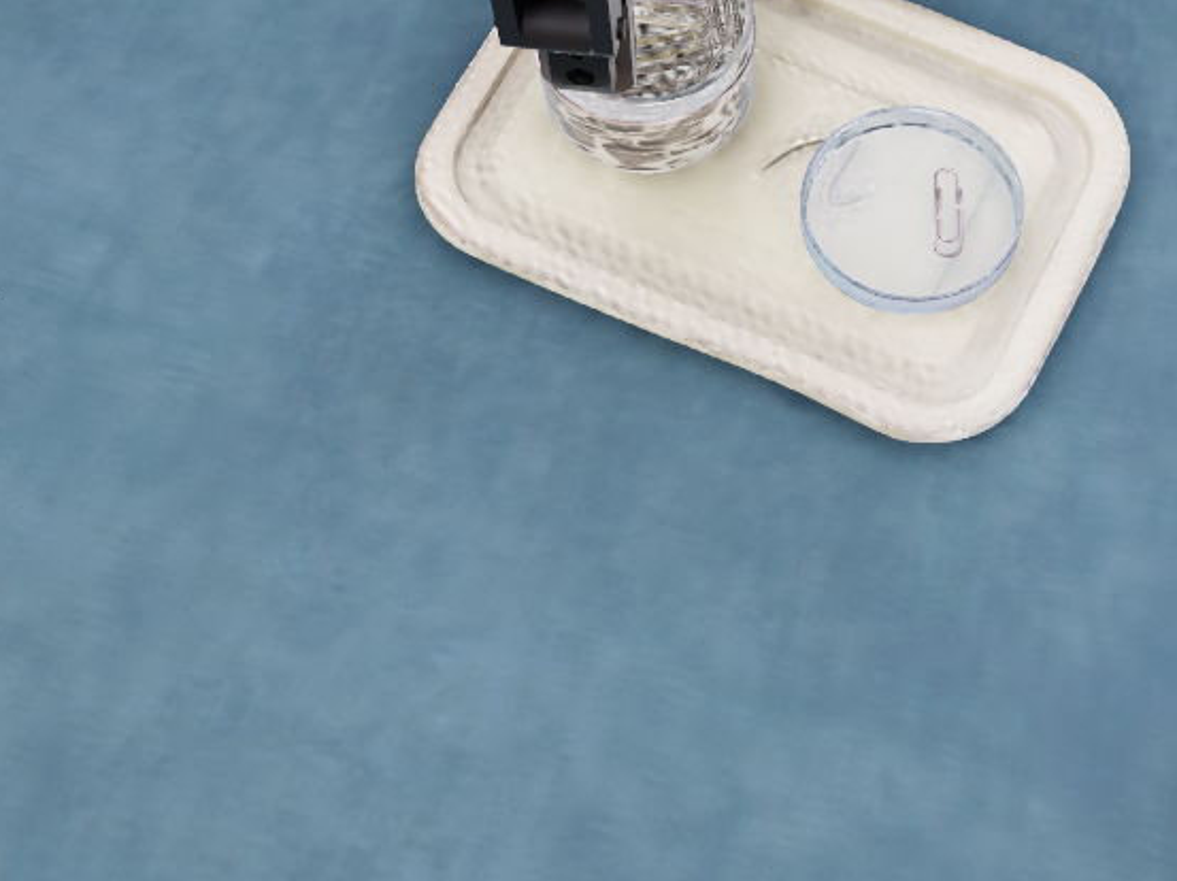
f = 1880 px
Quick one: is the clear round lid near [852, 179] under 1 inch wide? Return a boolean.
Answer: False
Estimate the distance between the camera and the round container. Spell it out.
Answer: Twenty inches
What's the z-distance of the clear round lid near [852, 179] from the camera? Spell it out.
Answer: Twenty inches
